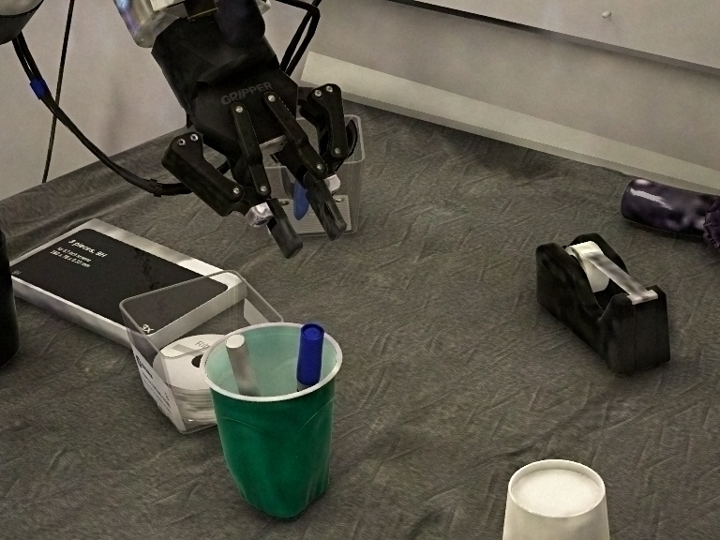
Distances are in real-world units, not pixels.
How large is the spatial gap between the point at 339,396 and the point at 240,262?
0.818 feet

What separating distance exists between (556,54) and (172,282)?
0.459 m

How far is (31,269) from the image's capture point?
1.623 meters

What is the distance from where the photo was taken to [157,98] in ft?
7.115

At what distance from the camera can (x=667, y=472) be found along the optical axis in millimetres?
1360

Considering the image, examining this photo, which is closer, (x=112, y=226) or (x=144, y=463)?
(x=144, y=463)

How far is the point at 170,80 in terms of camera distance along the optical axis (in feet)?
4.112

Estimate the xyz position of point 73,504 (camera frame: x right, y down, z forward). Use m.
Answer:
(-0.210, 0.172, 1.352)

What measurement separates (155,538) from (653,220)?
1.930 feet

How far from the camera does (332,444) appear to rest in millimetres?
1406

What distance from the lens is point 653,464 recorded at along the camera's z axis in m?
1.368

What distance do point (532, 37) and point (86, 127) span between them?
27.42 inches

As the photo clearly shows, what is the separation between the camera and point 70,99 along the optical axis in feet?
7.442

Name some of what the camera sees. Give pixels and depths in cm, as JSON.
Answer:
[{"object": "pen", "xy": [239, 352], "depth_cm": 122.7}, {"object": "purple folded umbrella", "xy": [690, 205], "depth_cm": 164.3}, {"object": "black tape dispenser", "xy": [621, 305], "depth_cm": 143.8}]

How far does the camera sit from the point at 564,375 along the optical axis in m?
1.473

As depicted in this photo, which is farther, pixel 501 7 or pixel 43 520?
pixel 501 7

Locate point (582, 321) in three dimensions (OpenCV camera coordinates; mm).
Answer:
(182, 42, 1502)

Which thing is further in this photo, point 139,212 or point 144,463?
point 139,212
